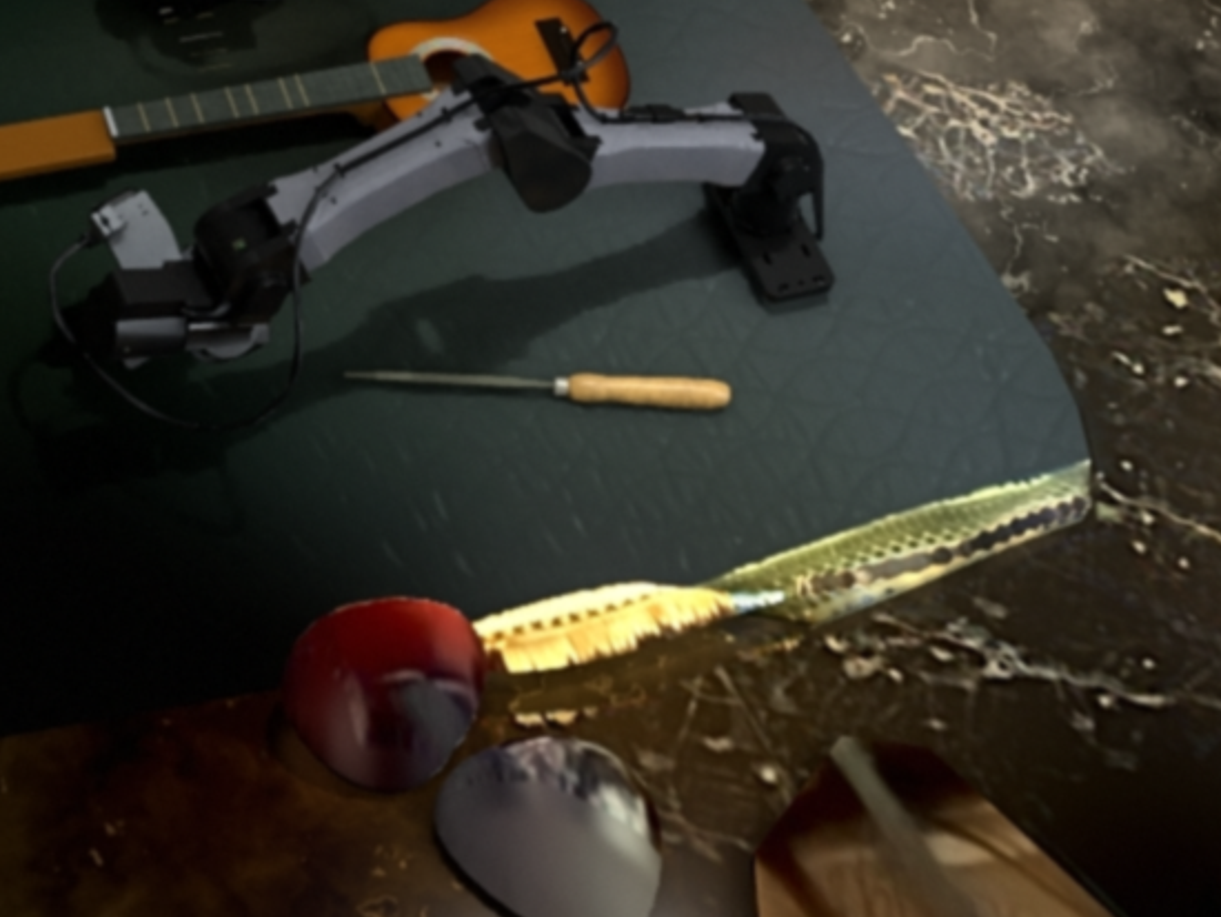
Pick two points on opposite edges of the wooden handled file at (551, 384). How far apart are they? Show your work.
True span ≈ 32.7 cm
Endpoints: (357, 373), (730, 395)
Span in pixels = √((730 − 357)² + (395 − 373)²) = 374 px
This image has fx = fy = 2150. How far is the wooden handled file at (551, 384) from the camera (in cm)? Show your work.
Distance = focal length × true span / span in pixels = 2150 × 32.7 / 374 = 188.0 cm
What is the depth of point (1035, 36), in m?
2.31
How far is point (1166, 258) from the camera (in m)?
2.15
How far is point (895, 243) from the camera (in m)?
2.09
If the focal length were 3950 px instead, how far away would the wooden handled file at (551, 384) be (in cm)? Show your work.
Distance = focal length × true span / span in pixels = 3950 × 32.7 / 374 = 345.4 cm
